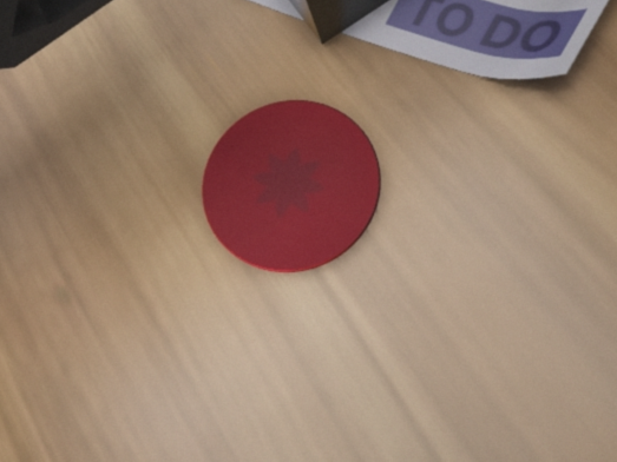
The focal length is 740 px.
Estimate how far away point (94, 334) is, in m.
0.378
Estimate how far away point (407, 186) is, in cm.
35.6
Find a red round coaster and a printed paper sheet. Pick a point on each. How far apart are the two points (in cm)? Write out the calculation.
Red round coaster: pixel (276, 186), depth ≈ 37.2 cm
Printed paper sheet: pixel (501, 14), depth ≈ 36.7 cm
Offset in the image plane ≈ 14.1 cm
Depth offset = 37.2 - 36.7 = 0.5 cm
Distance = sqrt(offset in the image plane^2 + depth offset^2) = sqrt(14.1^2 + 0.5^2) = 14.1 cm
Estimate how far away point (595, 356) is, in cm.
31.0
